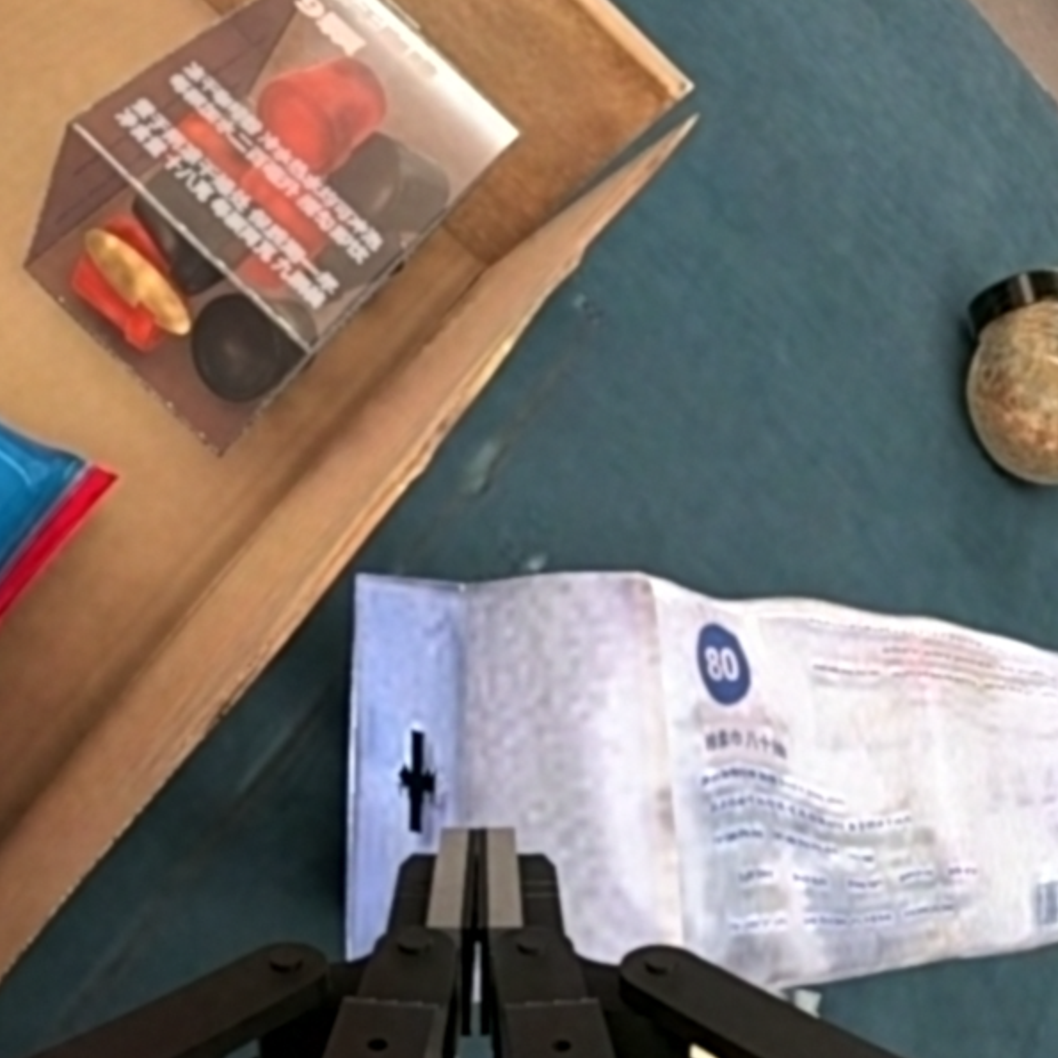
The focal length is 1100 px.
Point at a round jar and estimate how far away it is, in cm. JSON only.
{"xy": [1023, 386], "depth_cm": 49.1}
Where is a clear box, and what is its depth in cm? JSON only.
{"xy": [185, 258], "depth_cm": 25.9}
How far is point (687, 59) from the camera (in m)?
0.524
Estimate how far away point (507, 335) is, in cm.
24.7
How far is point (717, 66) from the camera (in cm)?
53.6
